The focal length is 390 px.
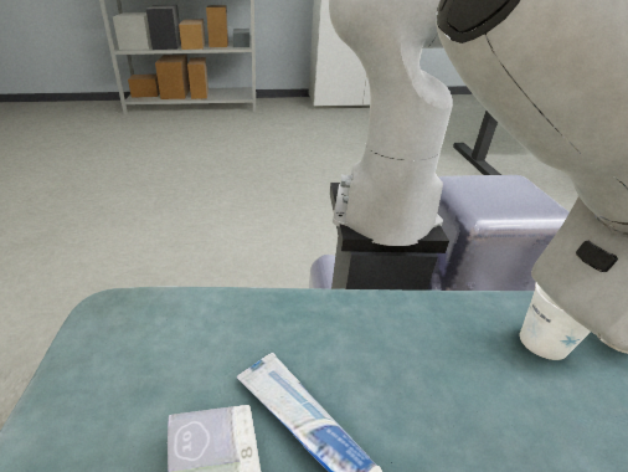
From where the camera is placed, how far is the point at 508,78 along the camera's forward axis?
0.528 ft

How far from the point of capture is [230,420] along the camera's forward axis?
0.35 meters

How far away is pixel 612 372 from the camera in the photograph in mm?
504

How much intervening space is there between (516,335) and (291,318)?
0.943ft

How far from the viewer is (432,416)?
0.43 metres

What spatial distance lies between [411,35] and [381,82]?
6.5 cm

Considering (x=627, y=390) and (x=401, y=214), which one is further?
(x=401, y=214)

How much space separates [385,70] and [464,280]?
42.3 cm

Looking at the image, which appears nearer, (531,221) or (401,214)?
(401,214)

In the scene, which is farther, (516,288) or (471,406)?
(516,288)

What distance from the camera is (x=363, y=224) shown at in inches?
25.98

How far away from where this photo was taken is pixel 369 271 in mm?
680

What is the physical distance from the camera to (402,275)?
2.262ft

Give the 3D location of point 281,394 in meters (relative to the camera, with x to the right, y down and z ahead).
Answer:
(-0.037, 0.168, 0.409)

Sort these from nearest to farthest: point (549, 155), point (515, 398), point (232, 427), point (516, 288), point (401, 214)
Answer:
point (549, 155)
point (232, 427)
point (515, 398)
point (401, 214)
point (516, 288)

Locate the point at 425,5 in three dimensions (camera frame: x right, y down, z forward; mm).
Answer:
(123, -264, 480)

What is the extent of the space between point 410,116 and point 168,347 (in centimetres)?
43.9

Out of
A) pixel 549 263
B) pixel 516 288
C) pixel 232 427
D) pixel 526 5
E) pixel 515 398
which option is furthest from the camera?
pixel 516 288

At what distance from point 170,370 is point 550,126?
426mm

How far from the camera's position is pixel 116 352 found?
0.45 metres

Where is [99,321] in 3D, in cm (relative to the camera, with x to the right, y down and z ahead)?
(-29.0, 11.6, 48.8)

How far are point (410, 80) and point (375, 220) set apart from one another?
21.3 centimetres

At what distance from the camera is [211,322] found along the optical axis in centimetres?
50.6
